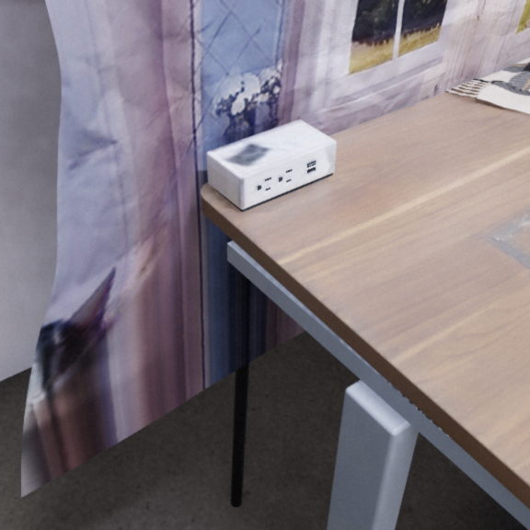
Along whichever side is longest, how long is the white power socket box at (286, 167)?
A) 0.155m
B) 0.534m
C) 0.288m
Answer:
A
